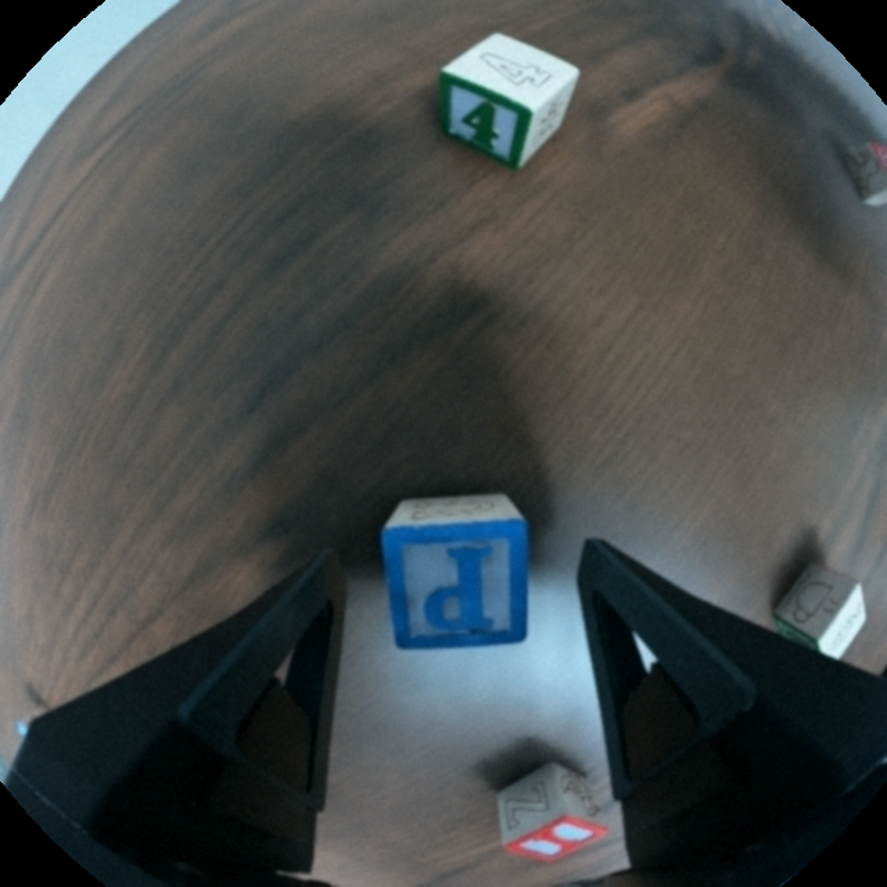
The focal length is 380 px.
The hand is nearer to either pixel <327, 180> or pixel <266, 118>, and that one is pixel <327, 180>.
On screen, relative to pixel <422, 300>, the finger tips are lower.
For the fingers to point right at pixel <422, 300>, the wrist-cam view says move up.
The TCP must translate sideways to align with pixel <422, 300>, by 1.1 centimetres to the left.
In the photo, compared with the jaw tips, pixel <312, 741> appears lower.
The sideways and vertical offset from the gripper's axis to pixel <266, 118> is 7.4 centimetres to the left and 13.6 centimetres up.
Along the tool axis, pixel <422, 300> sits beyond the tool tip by 4.5 centimetres.
